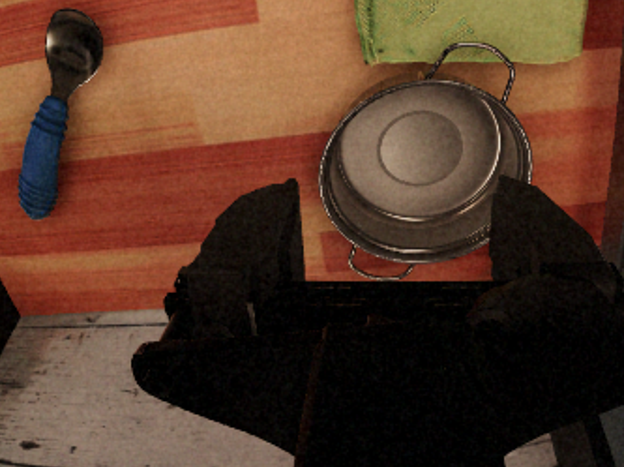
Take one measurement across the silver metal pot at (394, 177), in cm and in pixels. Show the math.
Real size ≈ 9.9 cm
Edges: (324, 209), (520, 122)
Size in the image = √((520 - 324)² + (209 - 122)²) = 214 px
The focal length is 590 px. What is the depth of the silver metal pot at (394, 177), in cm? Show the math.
Depth = focal length × real size / size in the image = 590 × 9.9 / 214 = 27.3 cm
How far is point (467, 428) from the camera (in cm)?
7.6
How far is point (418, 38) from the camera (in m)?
0.26
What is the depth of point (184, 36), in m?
0.26
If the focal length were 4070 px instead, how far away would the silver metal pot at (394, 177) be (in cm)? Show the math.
Depth = focal length × real size / size in the image = 4070 × 9.9 / 214 = 188.3 cm
